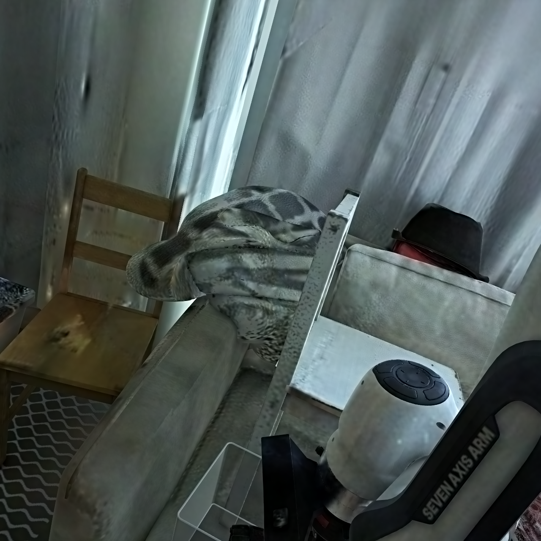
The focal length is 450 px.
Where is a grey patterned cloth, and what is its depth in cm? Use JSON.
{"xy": [254, 273], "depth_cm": 88.9}
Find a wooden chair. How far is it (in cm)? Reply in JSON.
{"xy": [77, 362], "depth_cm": 101.0}
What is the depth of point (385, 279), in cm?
94.8
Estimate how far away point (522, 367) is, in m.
0.27
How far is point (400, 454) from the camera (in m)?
0.41
